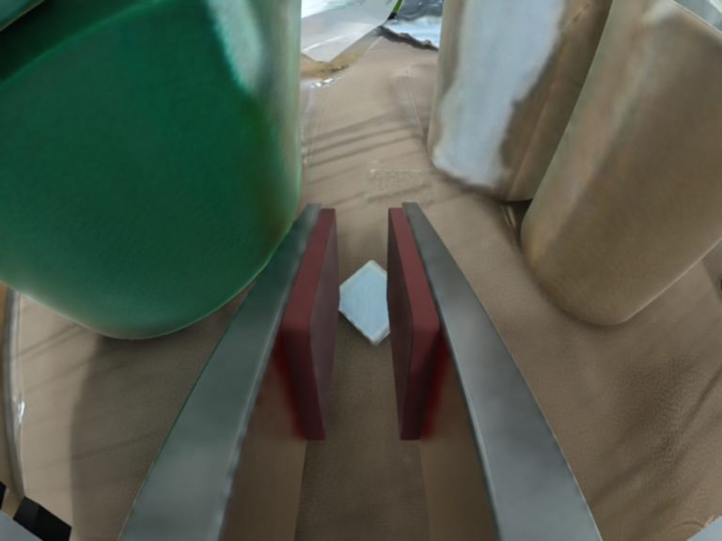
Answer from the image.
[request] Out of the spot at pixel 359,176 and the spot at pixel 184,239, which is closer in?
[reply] The spot at pixel 184,239
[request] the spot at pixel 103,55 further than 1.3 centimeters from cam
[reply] Yes
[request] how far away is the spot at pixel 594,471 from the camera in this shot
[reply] Around 7.3 centimeters
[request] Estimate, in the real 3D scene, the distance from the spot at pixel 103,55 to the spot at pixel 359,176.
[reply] Around 11.2 centimeters
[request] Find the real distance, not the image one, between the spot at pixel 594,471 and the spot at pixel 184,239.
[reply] Around 13.2 centimeters
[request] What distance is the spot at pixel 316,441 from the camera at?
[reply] Around 8.5 centimeters
